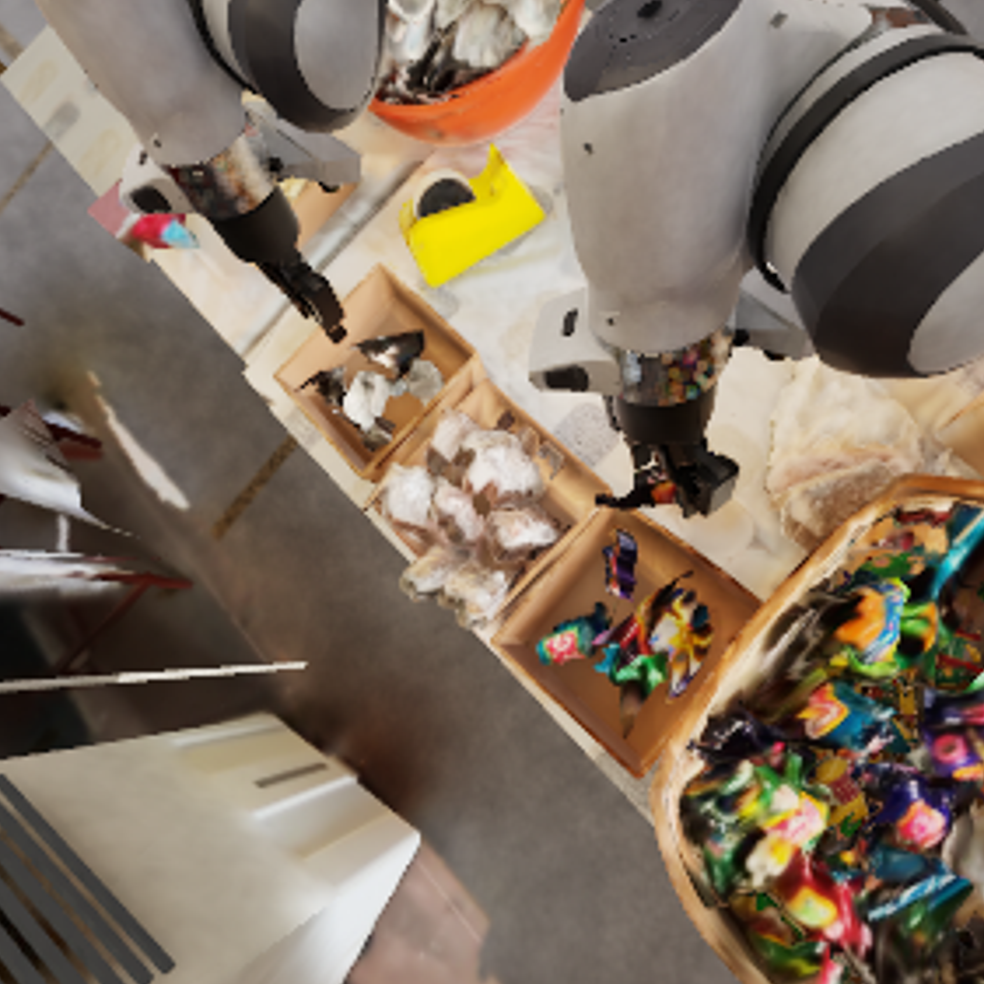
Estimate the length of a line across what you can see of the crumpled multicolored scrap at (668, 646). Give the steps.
Actual size ≈ 10.0 cm
Edge pixels: (637, 607), (692, 676)
Apparent size = √((692 - 637)² + (676 - 607)²) = 88 px
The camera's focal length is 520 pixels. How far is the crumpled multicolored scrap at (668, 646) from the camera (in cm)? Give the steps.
Depth = focal length · actual size / apparent size = 520 · 10.0 / 88 = 59.1 cm
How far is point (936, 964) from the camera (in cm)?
47.3
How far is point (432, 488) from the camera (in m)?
0.65
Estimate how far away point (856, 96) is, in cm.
19.8
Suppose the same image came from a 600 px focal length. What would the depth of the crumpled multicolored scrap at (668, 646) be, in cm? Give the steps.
Depth = focal length · actual size / apparent size = 600 · 10.0 / 88 = 68.2 cm
